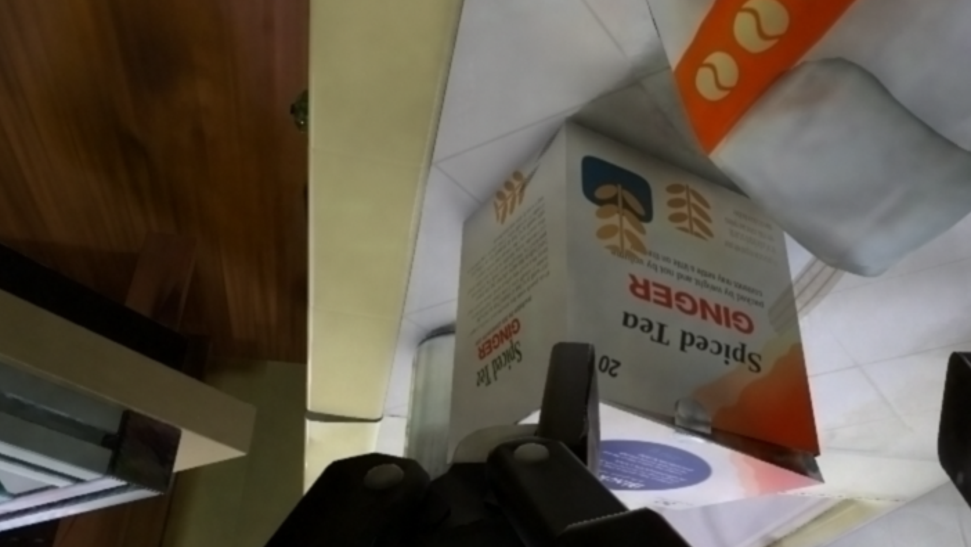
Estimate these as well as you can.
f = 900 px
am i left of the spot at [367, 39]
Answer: no
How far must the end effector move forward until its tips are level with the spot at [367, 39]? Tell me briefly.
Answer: Around 198 millimeters to go.
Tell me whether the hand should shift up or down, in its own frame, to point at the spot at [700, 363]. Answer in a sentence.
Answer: Shift down.
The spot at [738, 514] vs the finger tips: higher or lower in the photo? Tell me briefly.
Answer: The spot at [738, 514] is lower in the photo.
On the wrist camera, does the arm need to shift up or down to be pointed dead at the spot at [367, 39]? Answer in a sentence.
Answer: Shift up.
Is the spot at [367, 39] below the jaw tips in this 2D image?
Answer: No.
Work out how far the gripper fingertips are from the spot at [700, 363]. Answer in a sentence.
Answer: The gap is 202 millimeters.
